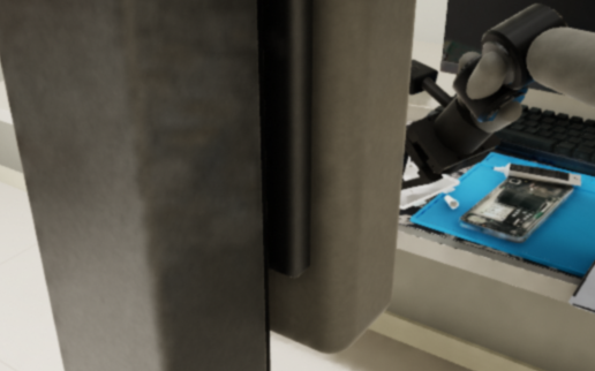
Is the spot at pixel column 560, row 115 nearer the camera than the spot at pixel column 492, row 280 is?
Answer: Yes
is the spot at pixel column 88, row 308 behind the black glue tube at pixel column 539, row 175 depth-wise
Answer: No
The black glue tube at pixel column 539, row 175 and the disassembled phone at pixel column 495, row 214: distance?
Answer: Approx. 10.5 cm
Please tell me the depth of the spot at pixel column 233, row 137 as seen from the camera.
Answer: Approx. 40.3 cm
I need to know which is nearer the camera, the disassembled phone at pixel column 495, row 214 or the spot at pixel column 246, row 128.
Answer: The spot at pixel column 246, row 128
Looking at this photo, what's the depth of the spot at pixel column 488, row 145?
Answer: Approx. 90.8 cm
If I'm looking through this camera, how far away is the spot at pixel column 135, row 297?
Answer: Approx. 39.1 cm
